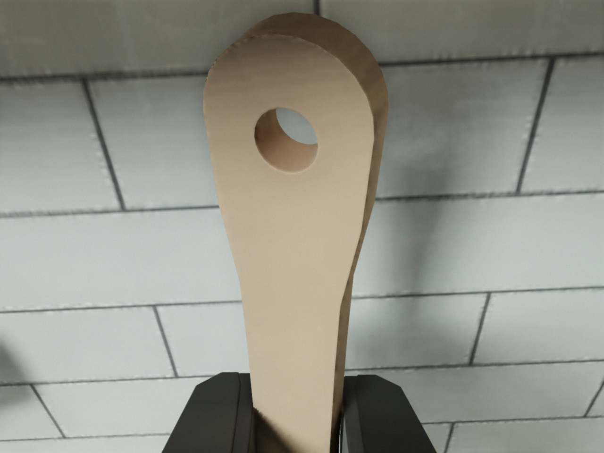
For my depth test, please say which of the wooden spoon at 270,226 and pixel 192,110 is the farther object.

pixel 192,110

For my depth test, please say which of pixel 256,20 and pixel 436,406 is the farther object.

pixel 436,406

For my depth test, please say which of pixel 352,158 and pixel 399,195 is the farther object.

pixel 399,195

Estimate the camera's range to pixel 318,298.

about 8.7 centimetres

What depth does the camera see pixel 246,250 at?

about 8.6 centimetres

